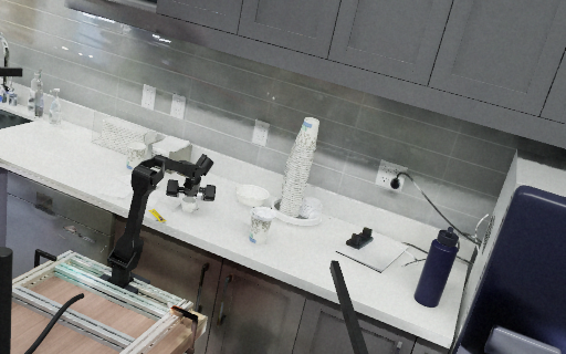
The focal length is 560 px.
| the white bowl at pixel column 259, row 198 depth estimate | 2.50 metres. |
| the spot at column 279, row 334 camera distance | 2.10 metres. |
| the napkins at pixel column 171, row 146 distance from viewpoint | 2.61 metres. |
